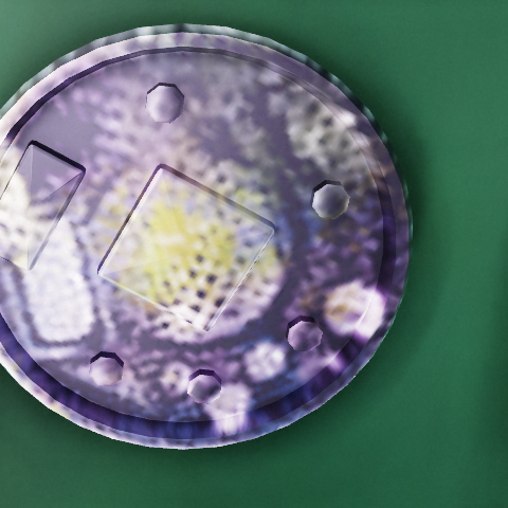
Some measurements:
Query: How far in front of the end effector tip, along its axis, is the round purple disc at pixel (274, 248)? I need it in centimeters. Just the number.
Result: 0.8
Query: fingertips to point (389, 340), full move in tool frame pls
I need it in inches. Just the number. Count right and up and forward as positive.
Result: [0.9, -0.4, 0.5]
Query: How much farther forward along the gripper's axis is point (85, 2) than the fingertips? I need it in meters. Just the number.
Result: 0.013
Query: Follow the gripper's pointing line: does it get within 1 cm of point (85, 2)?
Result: no
